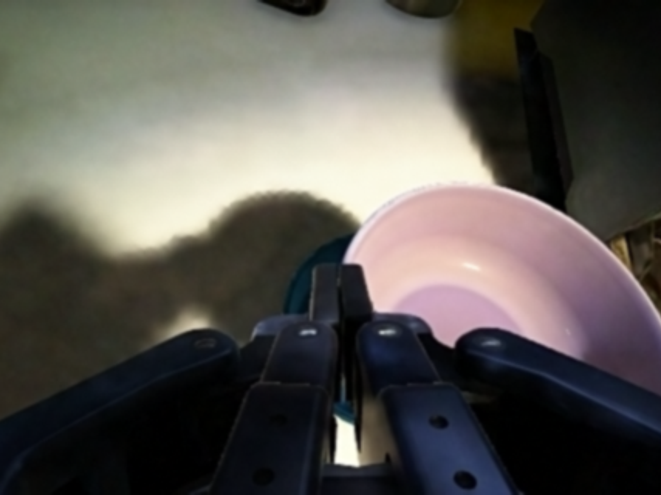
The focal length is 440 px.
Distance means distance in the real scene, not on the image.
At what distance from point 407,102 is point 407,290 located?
275 mm

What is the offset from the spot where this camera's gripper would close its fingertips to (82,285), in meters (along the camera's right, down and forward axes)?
(-0.150, 0.008, 0.127)

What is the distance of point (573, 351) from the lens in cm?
17.3

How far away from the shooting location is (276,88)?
375mm

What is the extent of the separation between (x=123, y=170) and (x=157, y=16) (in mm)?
175

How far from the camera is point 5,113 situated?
306 mm

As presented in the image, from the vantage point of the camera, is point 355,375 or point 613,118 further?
point 613,118

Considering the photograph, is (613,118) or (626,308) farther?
(613,118)

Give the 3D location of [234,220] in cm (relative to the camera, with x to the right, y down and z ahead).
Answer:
(-6.7, -1.9, 30.4)

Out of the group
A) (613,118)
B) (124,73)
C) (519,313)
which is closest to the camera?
(519,313)

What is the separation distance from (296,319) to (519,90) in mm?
438

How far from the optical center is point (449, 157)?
38.0 centimetres

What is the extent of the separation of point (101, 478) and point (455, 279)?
149 mm

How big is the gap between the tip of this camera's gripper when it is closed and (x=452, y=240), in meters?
0.070

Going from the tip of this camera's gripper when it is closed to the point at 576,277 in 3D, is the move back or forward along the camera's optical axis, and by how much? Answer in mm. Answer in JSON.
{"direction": "forward", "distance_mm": 38}

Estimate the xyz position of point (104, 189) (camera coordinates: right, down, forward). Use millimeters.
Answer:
(-153, -39, 293)

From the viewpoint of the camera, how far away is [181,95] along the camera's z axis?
0.349 m

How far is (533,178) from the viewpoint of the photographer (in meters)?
0.389

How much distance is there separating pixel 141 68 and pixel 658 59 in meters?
0.368

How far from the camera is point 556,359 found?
0.076 metres

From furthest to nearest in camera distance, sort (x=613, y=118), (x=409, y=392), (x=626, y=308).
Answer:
1. (x=613, y=118)
2. (x=626, y=308)
3. (x=409, y=392)

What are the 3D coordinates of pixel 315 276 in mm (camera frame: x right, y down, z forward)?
(-4, 8, 120)

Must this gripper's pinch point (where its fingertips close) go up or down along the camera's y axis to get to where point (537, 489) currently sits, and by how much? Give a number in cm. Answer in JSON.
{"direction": "down", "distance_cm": 2.8}

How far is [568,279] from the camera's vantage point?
0.173 m

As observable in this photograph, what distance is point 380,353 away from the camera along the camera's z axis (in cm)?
7.9

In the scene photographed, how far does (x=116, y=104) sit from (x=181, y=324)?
0.185 meters

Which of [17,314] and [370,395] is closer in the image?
[370,395]
